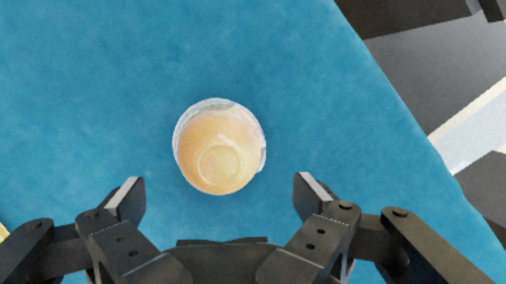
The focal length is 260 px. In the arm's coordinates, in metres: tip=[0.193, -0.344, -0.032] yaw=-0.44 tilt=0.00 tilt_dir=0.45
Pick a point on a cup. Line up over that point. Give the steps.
Cup: at (219, 150)
Going straight down, the gripper lands at: (218, 161)
Gap right in the picture ~ 0.000 m
Gap up in the picture ~ 0.009 m
Picture right, in the arm's axes = (cos(yaw), sin(yaw)) = (cos(-0.44), sin(-0.44)) = (0.905, -0.426)
Picture up, in the arm's axes = (-sin(yaw), cos(yaw)) = (0.426, 0.905)
Move = gap right * picture right + gap up * picture up = 0.000 * (0.905, -0.426) + 0.009 * (0.426, 0.905) = (0.004, 0.008) m
New position = tip + move = (0.193, -0.344) + (0.004, 0.008) = (0.197, -0.336) m
Distance to move = sqrt(0.004**2 + 0.008**2) = 0.009 m
Lined up before moving (within 0.02 m)? 0.009 < 0.02, so yes
